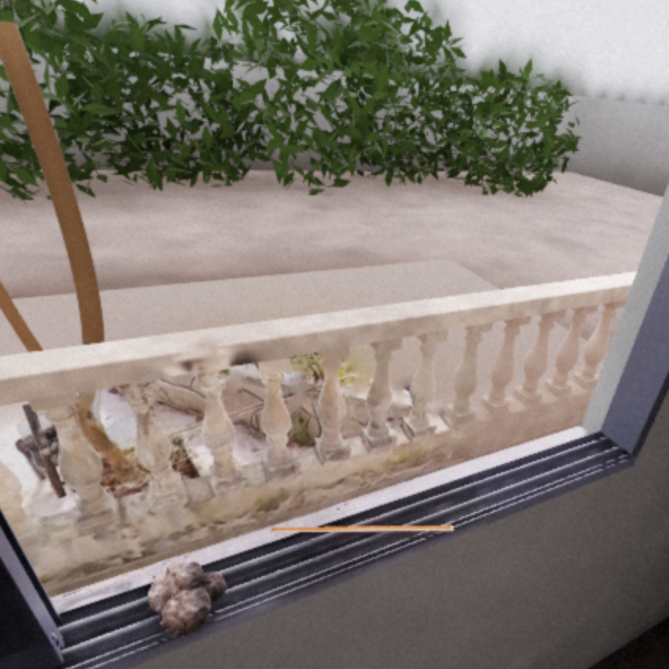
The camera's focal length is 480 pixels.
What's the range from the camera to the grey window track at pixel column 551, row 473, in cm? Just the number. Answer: 76.4
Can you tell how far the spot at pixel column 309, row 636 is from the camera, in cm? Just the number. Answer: 65.0
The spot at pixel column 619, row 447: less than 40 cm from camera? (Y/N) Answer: N.
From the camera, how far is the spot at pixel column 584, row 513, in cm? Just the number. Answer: 82.3
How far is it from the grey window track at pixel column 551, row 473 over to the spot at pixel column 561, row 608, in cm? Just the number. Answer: 50.3
